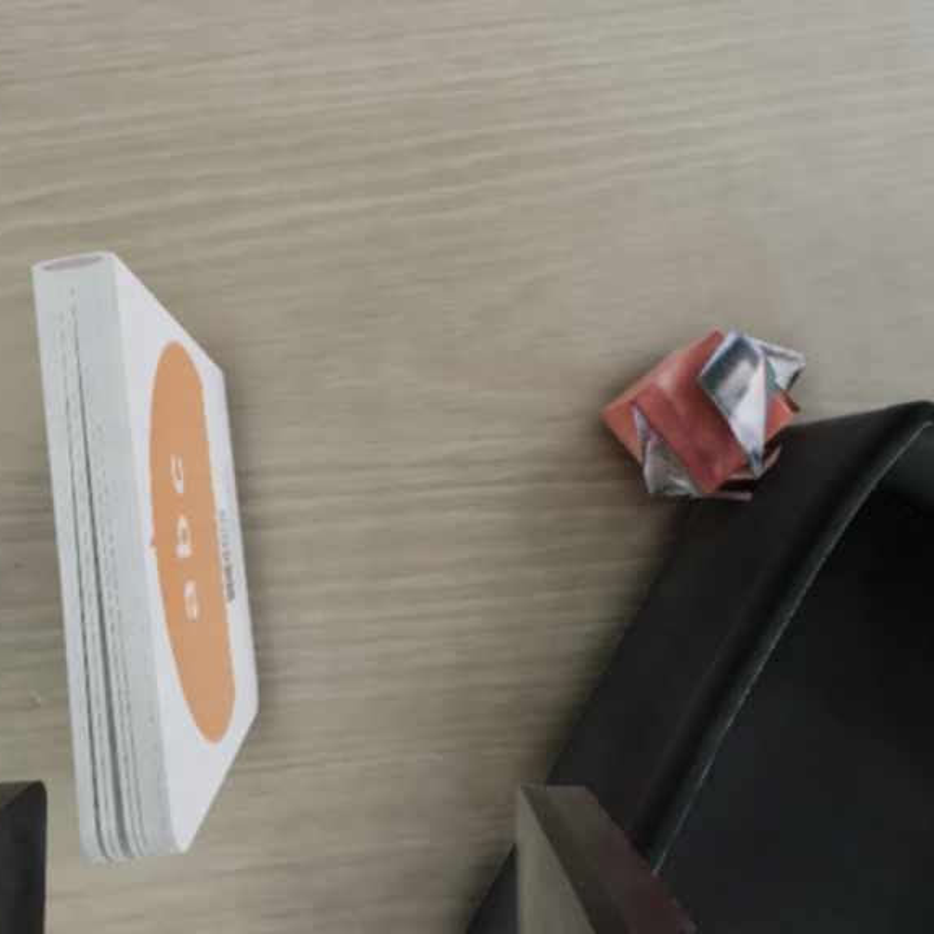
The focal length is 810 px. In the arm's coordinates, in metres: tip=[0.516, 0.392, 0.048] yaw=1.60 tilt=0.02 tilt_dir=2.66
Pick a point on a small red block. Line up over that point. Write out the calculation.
Small red block: at (683, 428)
Going straight down, the gripper lands at: (326, 649)
Error right in the picture ≈ 0.087 m
Error up in the picture ≈ 0.056 m
Picture right, in the arm's axes = (cos(yaw), sin(yaw)) = (cos(1.60), sin(1.60)) = (-0.029, 1.000)
Picture up, in the arm's axes = (-sin(yaw), cos(yaw)) = (-1.000, -0.029)
Move = error right × picture right + error up × picture up = 0.087 × (-0.029, 1.000) + 0.056 × (-1.000, -0.029) = (-0.059, 0.085) m
New position = tip + move = (0.516, 0.392) + (-0.059, 0.085) = (0.457, 0.477) m
Distance to move = √((-0.059)² + 0.085²) = 0.103 m
Lined up already (within 0.02 m)? 0.103 ≥ 0.02, so no
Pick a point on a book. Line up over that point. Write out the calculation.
Book: at (122, 419)
Going straight down, the gripper lands at: (326, 649)
Error right in the picture ≈ -0.026 m
Error up in the picture ≈ 0.050 m
Picture right, in the arm's axes = (cos(yaw), sin(yaw)) = (cos(1.60), sin(1.60)) = (-0.029, 1.000)
Picture up, in the arm's axes = (-sin(yaw), cos(yaw)) = (-1.000, -0.029)
Move = error right × picture right + error up × picture up = -0.026 × (-0.029, 1.000) + 0.050 × (-1.000, -0.029) = (-0.049, -0.027) m
New position = tip + move = (0.516, 0.392) + (-0.049, -0.027) = (0.467, 0.365) m
Distance to move = √((-0.049)² + (-0.027)²) = 0.056 m
Lined up already (within 0.02 m)? 0.056 ≥ 0.02, so no
